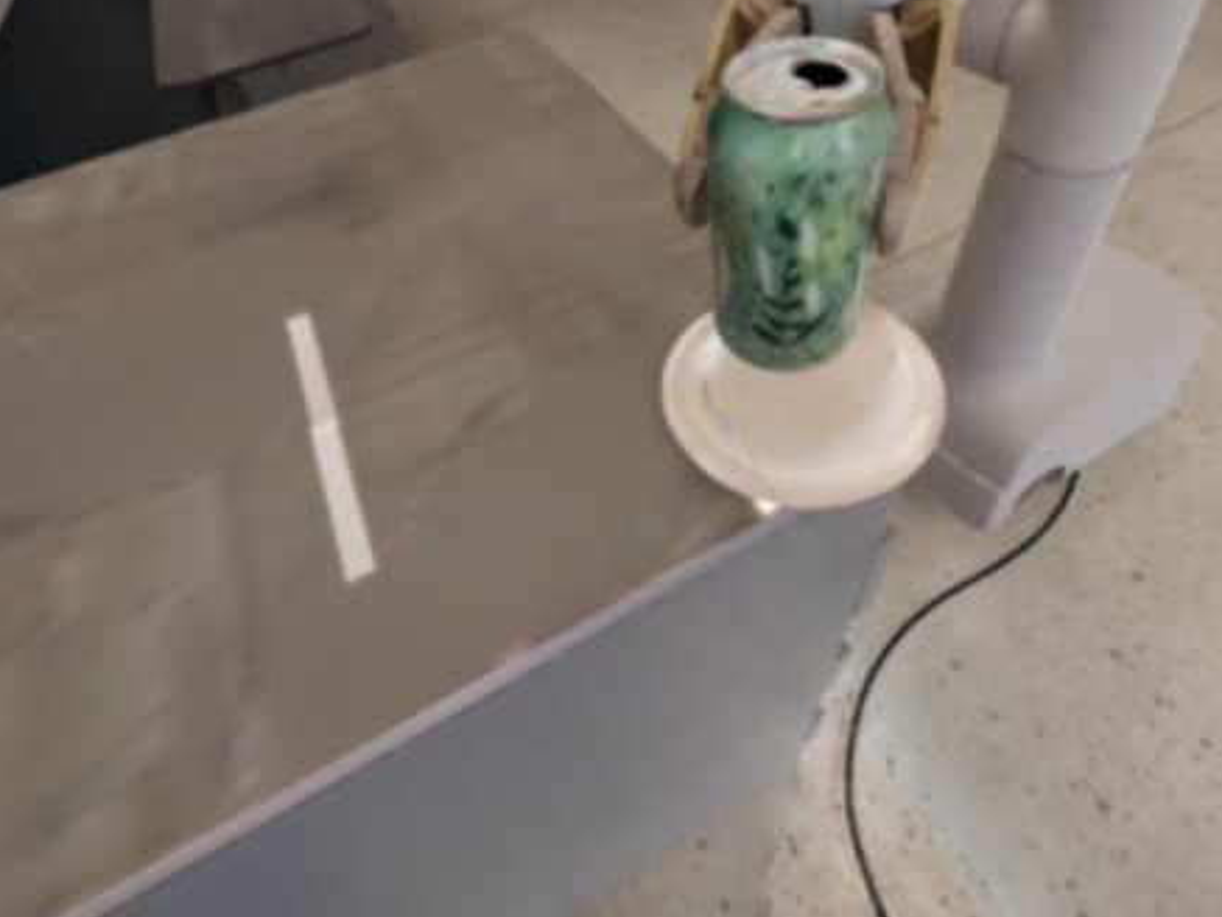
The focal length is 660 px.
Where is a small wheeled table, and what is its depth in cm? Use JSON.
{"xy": [275, 1], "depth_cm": 140.9}
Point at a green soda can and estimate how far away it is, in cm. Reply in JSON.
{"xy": [792, 138], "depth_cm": 20.9}
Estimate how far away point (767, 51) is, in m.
0.238
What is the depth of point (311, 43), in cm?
125.0
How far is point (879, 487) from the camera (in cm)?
31.7
